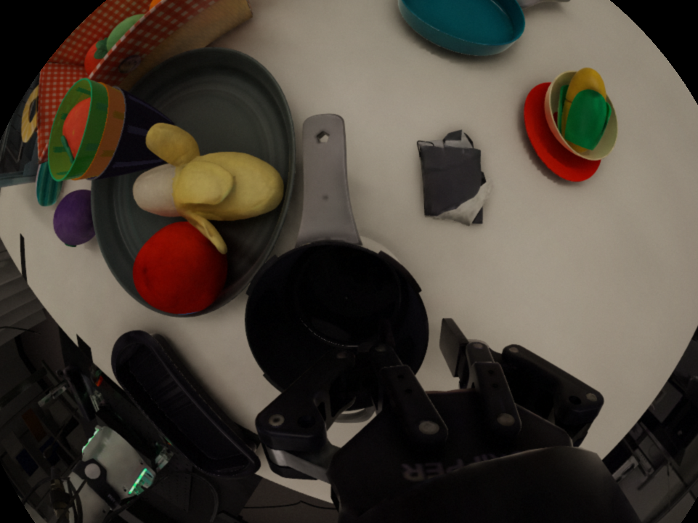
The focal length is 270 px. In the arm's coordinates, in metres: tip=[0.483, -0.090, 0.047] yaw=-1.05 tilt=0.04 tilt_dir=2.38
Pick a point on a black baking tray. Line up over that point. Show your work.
Black baking tray: pixel (224, 442)
Where the gripper would land: (406, 302)
Offset right in the image ≈ -0.235 m
Offset up in the image ≈ -0.219 m
Image right, in the arm's axes = (cos(yaw), sin(yaw)) = (cos(-1.05), sin(-1.05)) = (0.498, -0.867)
Image up, in the arm's axes = (-sin(yaw), cos(yaw)) = (0.867, 0.498)
Move = offset right × image right + offset up × image up = -0.235 × (0.498, -0.867) + (-0.219) × (0.867, 0.498) = (-0.307, 0.095) m
New position = tip + move = (0.483, -0.090) + (-0.307, 0.095) = (0.176, 0.005) m
Length of the move = √((-0.307)² + 0.095²) = 0.321 m
Lined up before the move (within 0.02 m)? 0.321 ≥ 0.02, so no
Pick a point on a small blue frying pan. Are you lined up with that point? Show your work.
Small blue frying pan: pixel (450, 19)
Where the gripper would land: (406, 302)
Offset right in the image ≈ 0.045 m
Offset up in the image ≈ 0.266 m
Image right, in the arm's axes = (cos(yaw), sin(yaw)) = (cos(-1.05), sin(-1.05)) = (0.498, -0.867)
Image up, in the arm's axes = (-sin(yaw), cos(yaw)) = (0.867, 0.498)
Move = offset right × image right + offset up × image up = 0.045 × (0.498, -0.867) + 0.266 × (0.867, 0.498) = (0.253, 0.093) m
New position = tip + move = (0.483, -0.090) + (0.253, 0.093) = (0.736, 0.003) m
Length of the move = √(0.253² + 0.093²) = 0.270 m
Lined up (within 0.02 m)? 0.270 ≥ 0.02, so no
